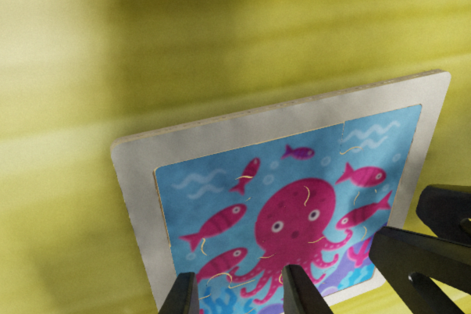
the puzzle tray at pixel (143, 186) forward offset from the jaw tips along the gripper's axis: 0.4 inches
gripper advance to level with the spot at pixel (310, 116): 1.1 inches
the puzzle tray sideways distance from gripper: 1.1 inches left
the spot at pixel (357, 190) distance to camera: 4.9 inches
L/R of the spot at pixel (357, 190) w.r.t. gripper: Right
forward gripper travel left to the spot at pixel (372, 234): 1.4 inches
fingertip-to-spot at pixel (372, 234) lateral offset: 2.4 inches right
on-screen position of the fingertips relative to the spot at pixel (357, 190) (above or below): Below
